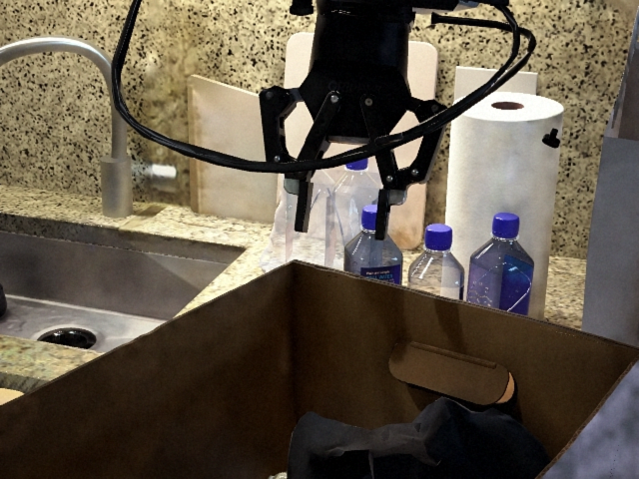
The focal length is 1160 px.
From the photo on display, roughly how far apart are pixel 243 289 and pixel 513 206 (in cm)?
53.1

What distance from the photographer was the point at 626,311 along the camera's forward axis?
1.071m

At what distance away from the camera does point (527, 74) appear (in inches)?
63.68

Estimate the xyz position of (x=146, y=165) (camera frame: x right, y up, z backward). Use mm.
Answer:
(-277, 119, -1858)

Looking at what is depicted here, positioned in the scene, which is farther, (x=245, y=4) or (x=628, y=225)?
(x=245, y=4)

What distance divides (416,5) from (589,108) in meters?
0.915

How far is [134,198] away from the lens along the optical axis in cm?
188.6

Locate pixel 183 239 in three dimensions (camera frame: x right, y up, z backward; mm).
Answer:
(-204, -1, -1737)

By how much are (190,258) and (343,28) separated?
3.169ft

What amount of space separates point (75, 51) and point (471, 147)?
667 mm

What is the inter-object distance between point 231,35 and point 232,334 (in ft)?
2.968

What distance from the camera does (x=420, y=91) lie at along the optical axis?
165.5 cm

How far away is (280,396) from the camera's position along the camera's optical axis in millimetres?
997

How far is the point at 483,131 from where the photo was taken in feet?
4.392

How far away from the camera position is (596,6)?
156.4cm

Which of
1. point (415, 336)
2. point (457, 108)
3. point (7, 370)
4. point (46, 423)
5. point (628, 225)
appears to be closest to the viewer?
point (457, 108)

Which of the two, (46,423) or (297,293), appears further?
(297,293)

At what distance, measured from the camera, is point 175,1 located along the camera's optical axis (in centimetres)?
174.9

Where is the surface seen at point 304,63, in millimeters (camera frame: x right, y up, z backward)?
(-23, 258, -1700)

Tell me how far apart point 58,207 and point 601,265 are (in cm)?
106.2

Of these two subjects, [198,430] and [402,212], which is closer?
[198,430]

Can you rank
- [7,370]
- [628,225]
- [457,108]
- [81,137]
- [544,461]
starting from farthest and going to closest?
[81,137] > [7,370] > [628,225] > [544,461] > [457,108]

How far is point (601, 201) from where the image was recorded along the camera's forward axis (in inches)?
39.21
